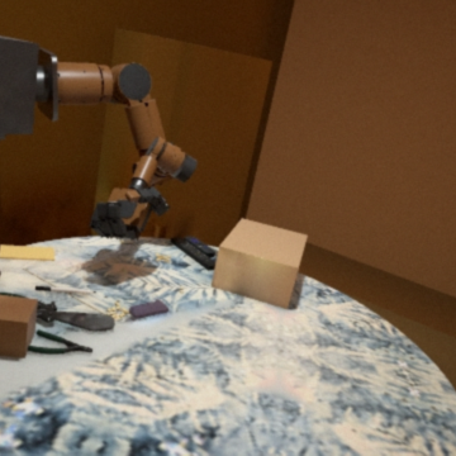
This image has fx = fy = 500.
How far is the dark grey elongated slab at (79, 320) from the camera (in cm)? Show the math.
Physical span ≈ 12.7 cm
Edge pixels: (57, 317), (115, 325)
Span in pixels = sqrt((115 - 57)^2 + (325 - 317)^2) = 59 px
Depth = focal length * physical span / span in pixels = 500 * 12.7 / 59 = 107.6 cm
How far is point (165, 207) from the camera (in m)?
1.34
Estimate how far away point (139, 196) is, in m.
1.24
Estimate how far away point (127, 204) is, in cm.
134.2
